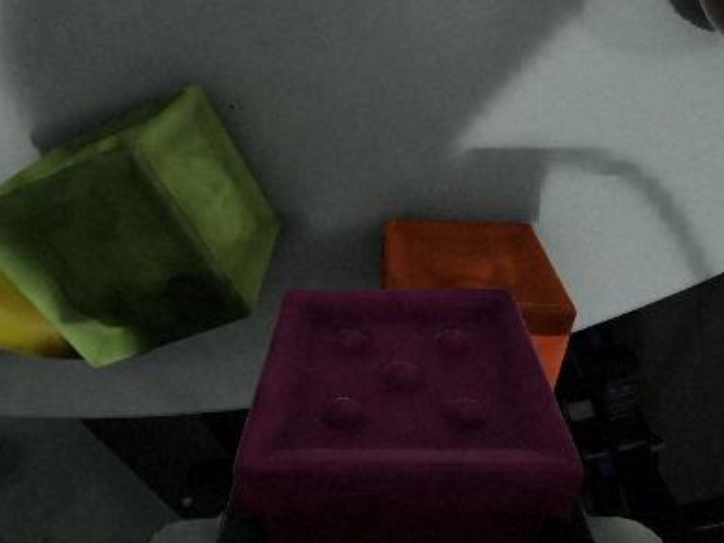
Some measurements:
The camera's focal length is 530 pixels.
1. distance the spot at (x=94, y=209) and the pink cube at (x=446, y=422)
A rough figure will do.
The distance is about 10 centimetres.
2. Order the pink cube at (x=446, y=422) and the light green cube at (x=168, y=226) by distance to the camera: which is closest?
The pink cube is nearer the lens.
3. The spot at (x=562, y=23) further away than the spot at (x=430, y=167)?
No
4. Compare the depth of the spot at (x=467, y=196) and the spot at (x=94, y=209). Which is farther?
It's the spot at (x=467, y=196).
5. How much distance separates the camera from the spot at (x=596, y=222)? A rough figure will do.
I'd say 19 centimetres.
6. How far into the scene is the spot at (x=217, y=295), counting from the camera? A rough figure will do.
15 centimetres or so.
